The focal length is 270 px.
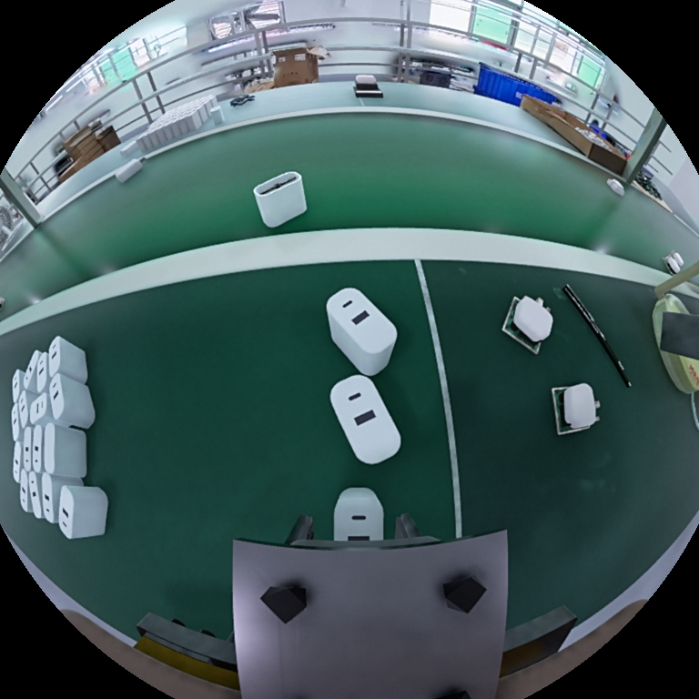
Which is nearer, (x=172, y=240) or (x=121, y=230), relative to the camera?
(x=172, y=240)

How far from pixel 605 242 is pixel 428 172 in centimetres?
29.9

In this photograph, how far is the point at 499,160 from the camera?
0.321 meters

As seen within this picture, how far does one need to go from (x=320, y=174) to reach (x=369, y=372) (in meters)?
0.263

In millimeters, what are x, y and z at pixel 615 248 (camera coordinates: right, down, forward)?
(417, -158, 251)

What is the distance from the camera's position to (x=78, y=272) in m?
0.253

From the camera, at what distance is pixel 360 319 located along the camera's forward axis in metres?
0.156

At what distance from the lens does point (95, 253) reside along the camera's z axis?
0.265m

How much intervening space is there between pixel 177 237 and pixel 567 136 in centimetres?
102.0

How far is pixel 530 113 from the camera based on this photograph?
1.707ft

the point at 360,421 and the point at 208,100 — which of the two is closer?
the point at 360,421

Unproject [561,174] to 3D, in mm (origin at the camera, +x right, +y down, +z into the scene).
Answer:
(414, -342, 329)

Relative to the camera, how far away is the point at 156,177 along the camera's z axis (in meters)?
0.337

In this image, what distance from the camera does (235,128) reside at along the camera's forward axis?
393mm

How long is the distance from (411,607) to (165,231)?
0.383 m

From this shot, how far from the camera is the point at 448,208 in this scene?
25.7cm

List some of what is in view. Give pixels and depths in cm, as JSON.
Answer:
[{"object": "brown cardboard tray", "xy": [552, 122], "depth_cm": 45.9}, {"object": "green conveyor belt", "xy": [450, 165], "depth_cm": 30.1}, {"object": "white charger casing", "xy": [363, 329], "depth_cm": 15.3}, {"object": "circuit board", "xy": [568, 410], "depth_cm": 15.3}]
